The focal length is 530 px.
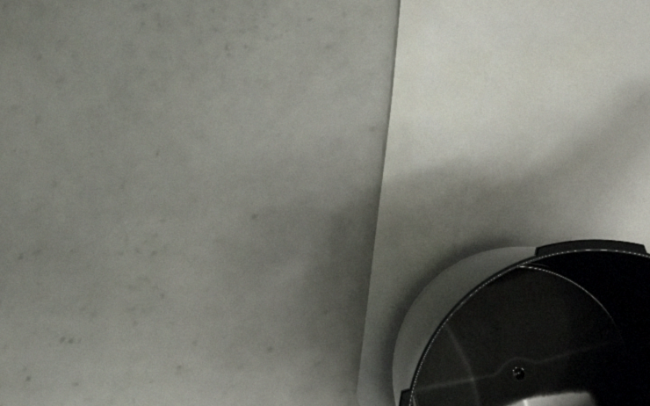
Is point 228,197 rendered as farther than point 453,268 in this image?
Yes

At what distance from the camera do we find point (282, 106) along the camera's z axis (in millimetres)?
247

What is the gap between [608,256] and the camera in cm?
18.3

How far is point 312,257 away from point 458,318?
0.07m

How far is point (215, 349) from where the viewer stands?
24.3cm

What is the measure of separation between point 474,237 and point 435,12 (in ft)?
0.34

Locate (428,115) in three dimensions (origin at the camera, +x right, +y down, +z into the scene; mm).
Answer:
(46, -40, 243)

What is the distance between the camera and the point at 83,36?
250mm

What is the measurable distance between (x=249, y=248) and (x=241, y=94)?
2.87 inches

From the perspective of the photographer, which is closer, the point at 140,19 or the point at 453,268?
the point at 453,268

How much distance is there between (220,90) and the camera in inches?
9.76

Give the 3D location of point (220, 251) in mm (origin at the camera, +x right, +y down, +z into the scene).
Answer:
(-49, 23, 245)

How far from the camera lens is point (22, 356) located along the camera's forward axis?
0.24m

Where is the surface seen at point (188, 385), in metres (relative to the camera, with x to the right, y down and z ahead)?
(-0.063, 0.083, 0.243)

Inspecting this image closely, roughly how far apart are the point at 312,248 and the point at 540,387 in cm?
11.2

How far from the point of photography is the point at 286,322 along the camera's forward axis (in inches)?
9.56

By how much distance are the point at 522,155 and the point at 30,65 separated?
0.24 metres

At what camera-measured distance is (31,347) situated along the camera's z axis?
0.803ft

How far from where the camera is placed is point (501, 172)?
24.1cm

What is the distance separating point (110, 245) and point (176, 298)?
41 mm
